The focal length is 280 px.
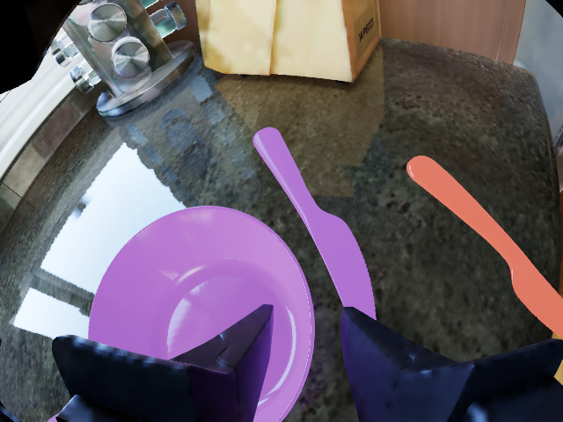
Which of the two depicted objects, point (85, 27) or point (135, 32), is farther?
point (135, 32)

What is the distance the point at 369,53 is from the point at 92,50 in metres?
0.330

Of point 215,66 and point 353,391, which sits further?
point 215,66

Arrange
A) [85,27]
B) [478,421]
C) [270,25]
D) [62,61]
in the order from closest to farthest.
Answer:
[478,421] → [270,25] → [85,27] → [62,61]

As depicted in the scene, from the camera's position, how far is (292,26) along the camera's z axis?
0.204 m

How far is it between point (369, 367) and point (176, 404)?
0.055 metres

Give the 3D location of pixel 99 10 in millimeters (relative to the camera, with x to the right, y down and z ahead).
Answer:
(-194, -215, 202)

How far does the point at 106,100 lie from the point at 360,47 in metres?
0.354

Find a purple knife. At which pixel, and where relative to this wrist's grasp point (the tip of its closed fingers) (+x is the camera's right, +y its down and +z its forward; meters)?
(330,242), offset (0.018, -0.024, 0.055)

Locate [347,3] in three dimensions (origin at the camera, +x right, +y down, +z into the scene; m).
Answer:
(0.051, -0.160, 0.172)

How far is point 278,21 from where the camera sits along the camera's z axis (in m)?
0.205

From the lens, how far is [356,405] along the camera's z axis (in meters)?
0.073

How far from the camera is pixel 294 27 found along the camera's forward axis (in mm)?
204

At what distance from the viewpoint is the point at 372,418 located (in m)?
0.061

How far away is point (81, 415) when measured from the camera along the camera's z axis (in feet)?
0.103

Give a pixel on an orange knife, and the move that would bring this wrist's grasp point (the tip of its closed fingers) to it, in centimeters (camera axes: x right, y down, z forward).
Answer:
(547, 302), offset (13.9, 0.9, -0.4)

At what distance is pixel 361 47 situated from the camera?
22.1cm

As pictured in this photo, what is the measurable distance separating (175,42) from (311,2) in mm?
317

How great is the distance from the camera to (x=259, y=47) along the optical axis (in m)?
0.237
